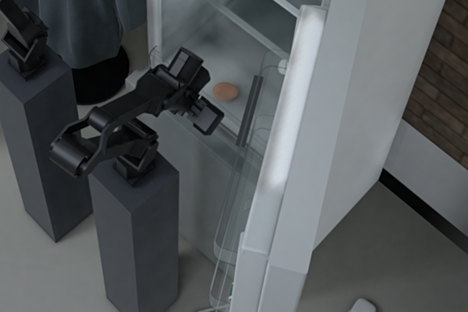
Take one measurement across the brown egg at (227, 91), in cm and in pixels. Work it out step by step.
Real size ≈ 5.9 cm
Opposite edges: (212, 91), (238, 91)
Size in pixels = 238 − 212 = 26 px
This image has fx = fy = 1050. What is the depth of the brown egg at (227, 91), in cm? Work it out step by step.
Distance = focal length × real size ÷ size in pixels = 1050 × 5.9 ÷ 26 = 238.3 cm
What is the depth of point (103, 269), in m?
2.74
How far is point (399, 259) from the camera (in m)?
3.01
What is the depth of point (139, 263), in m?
2.47
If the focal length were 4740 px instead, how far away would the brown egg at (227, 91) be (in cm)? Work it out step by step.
Distance = focal length × real size ÷ size in pixels = 4740 × 5.9 ÷ 26 = 1075.6 cm
